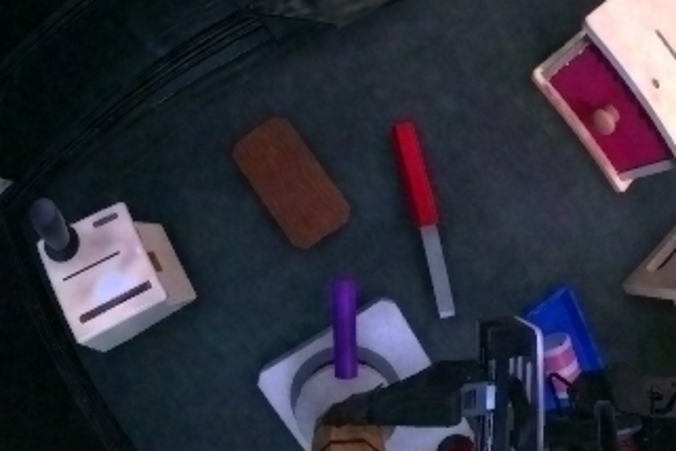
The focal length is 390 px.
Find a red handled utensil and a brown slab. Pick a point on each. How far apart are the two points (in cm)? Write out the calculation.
Red handled utensil: at (430, 241), depth ≈ 31.2 cm
Brown slab: at (283, 163), depth ≈ 31.2 cm
Difference in the image plane ≈ 13.8 cm
Depth difference = 31.2 − 31.2 = 0.0 cm
Distance = √(difference in the image plane² + depth difference²) = √(13.8² + 0.0²) = 13.8 cm
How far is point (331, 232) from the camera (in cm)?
32.1
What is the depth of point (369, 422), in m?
0.195
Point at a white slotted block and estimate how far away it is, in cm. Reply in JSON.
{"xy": [135, 268], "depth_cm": 21.3}
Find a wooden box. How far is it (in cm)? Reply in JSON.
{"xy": [647, 76], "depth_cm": 20.9}
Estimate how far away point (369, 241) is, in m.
0.321
